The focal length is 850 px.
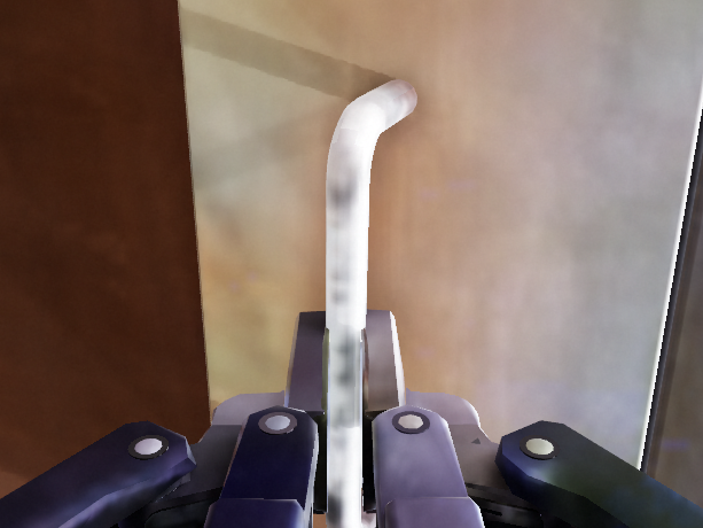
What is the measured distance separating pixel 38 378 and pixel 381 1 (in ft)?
0.929

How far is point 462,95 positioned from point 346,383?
2.39 inches

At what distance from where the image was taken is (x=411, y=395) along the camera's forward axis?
0.145m

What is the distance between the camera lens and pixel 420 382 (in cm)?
19.6

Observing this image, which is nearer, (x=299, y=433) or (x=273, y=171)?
(x=299, y=433)

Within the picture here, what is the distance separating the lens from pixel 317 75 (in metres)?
0.176

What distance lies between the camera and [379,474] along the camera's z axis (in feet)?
0.388

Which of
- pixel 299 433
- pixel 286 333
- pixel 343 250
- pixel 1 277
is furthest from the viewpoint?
pixel 1 277

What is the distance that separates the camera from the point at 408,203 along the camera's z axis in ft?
0.590

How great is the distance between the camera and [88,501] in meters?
0.112

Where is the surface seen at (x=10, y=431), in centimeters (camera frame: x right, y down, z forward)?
(-16.3, 8.0, 40.4)

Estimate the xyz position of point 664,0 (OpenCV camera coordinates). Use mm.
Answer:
(55, -46, 148)

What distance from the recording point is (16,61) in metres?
0.321

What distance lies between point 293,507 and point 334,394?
6.1 cm

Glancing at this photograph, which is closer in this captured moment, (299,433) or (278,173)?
(299,433)

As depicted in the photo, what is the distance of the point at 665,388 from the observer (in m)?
0.260

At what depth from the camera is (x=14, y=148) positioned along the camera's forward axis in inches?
13.29

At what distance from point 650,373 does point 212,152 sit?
0.348 feet

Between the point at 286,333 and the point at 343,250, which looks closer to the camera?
the point at 343,250

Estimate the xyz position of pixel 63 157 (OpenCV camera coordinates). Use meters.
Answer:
(-0.112, -0.041, 0.331)

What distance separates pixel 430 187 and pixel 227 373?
0.247 feet

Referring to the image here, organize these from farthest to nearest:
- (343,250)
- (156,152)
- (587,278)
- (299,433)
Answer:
1. (156,152)
2. (587,278)
3. (343,250)
4. (299,433)

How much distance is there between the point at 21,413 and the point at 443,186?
294 mm
